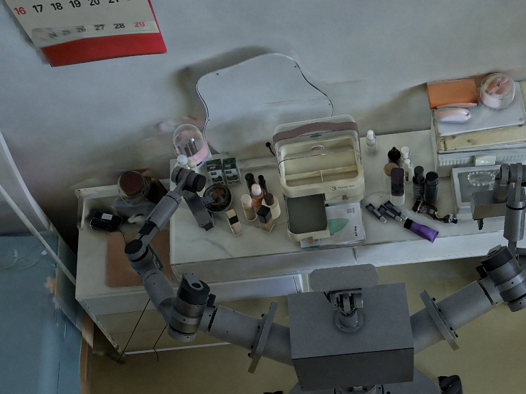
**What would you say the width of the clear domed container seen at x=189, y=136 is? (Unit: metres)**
0.09 m.

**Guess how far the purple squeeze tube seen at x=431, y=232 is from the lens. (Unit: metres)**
2.79 m.

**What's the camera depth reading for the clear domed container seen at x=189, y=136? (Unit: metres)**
2.83 m.

